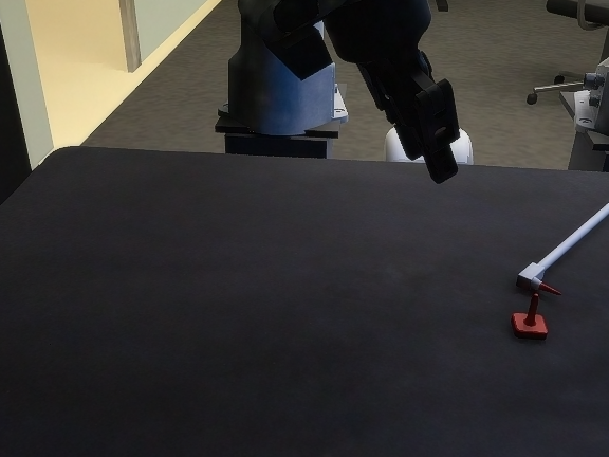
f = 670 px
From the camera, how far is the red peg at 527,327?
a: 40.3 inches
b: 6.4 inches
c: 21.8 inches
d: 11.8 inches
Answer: c
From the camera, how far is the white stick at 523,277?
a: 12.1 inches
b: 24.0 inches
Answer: b
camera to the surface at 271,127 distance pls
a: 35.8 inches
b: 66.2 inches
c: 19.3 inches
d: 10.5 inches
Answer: a
